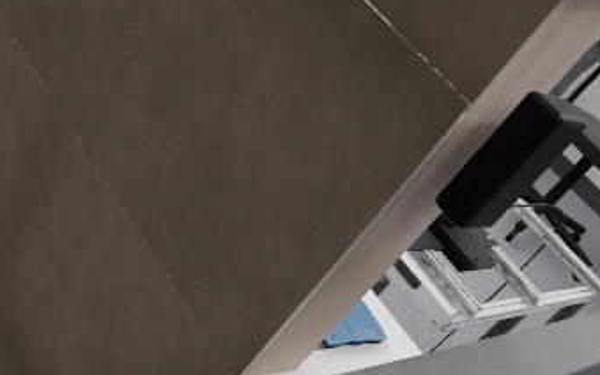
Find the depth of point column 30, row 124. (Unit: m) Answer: ~0.875 m
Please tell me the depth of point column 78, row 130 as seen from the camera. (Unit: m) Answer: ~0.821 m
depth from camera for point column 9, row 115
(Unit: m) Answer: ~0.902 m
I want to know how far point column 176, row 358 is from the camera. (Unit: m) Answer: ~0.724 m
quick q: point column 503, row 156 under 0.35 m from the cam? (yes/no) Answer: no
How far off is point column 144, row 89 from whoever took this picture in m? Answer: ~0.760 m
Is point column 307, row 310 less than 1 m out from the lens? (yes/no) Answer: yes
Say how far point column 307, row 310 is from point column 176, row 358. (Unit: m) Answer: ~0.145 m
